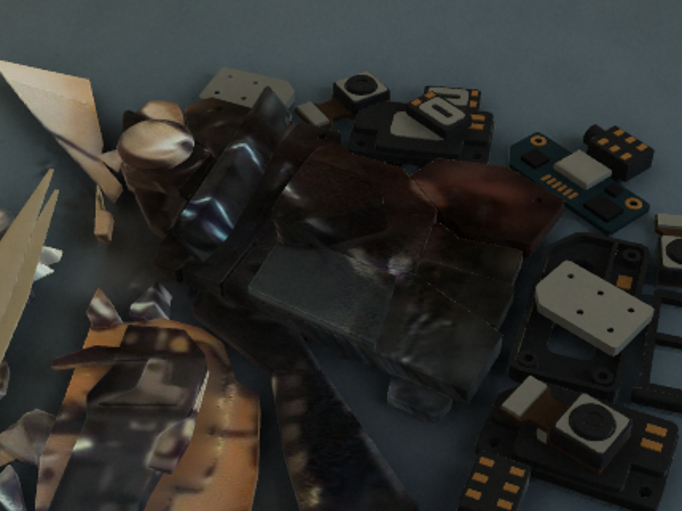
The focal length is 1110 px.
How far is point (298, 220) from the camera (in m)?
0.19
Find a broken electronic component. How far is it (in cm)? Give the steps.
Position in the image: (133, 417)
Edge pixels: (49, 436), (259, 443)
Size in pixels = √((259 − 49)² + (443 − 436)²) = 210 px
Physical size ≈ 3.1 cm
Distance = focal length × physical size ÷ size in pixels = 1110 × 3.1 ÷ 210 = 16.4 cm
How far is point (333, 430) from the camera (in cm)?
16.7
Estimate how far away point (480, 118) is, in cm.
22.2
